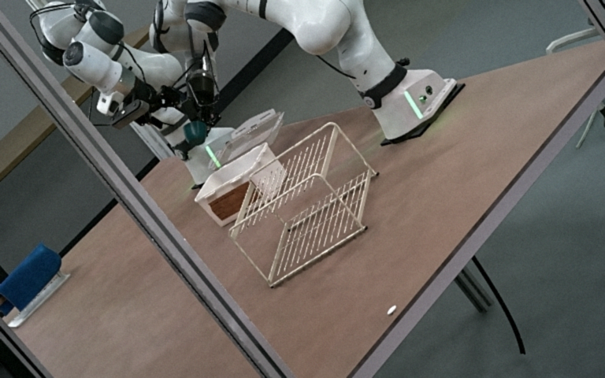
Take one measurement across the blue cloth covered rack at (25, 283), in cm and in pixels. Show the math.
Actual span ≈ 24.7 cm
Edges: (3, 312), (59, 256)
Span in pixels = √((59 - 3)² + (312 - 256)²) = 79 px
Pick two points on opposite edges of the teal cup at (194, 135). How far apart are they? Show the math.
Actual span ≈ 6.7 cm
Edges: (194, 121), (194, 145)
Span in pixels = 145 - 121 = 24 px
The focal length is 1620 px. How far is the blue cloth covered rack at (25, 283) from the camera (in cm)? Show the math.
Distance from the camera = focal length × actual span / span in pixels = 1620 × 24.7 / 79 = 506.5 cm
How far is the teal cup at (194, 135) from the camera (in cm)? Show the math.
Distance from the camera = focal length × actual span / span in pixels = 1620 × 6.7 / 24 = 452.2 cm
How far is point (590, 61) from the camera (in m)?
3.55
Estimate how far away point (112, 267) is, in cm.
482.5
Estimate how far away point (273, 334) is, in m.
3.48
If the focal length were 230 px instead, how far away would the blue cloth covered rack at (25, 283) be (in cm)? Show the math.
Distance from the camera = focal length × actual span / span in pixels = 230 × 24.7 / 79 = 71.9 cm
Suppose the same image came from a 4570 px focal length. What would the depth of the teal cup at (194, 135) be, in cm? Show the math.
Distance from the camera = focal length × actual span / span in pixels = 4570 × 6.7 / 24 = 1275.8 cm
